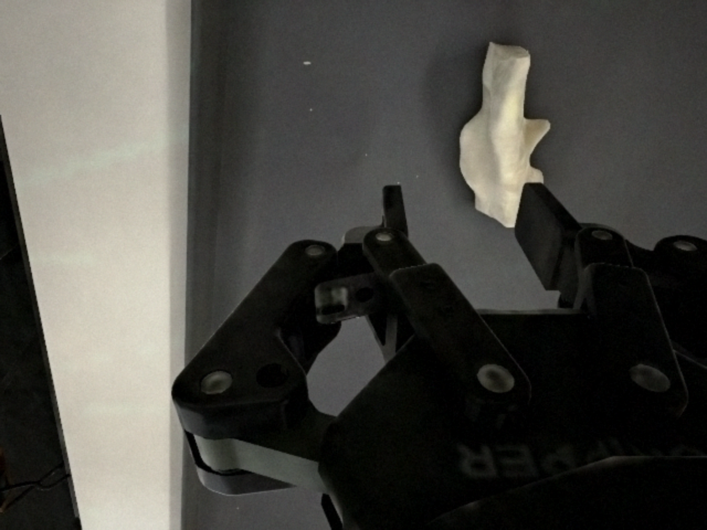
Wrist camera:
Of the spot at pixel (136,401) and the spot at pixel (69,177), which lies nearer to the camera?
Answer: the spot at pixel (69,177)
For this image, determine the depth of the spot at pixel (170,445).
Answer: 15.2 inches
How far off is the spot at pixel (580,158) from the spot at pixel (508,340)?
Answer: 7.4 inches
